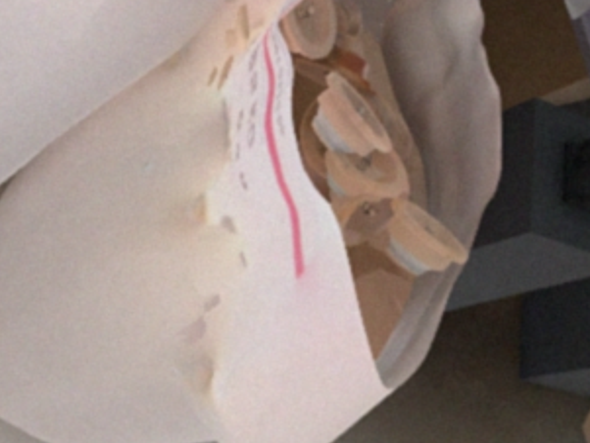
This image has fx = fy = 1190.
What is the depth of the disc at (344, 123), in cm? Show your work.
Actual span ≈ 6.3 cm
Endpoints: (321, 92), (368, 154)
Span in the image = √((368 − 321)² + (154 − 92)²) = 78 px
Depth = focal length × actual span / span in the image = 1190 × 6.3 / 78 = 96.1 cm
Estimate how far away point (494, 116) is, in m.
1.065
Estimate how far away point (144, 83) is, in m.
1.067
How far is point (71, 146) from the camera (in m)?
1.154
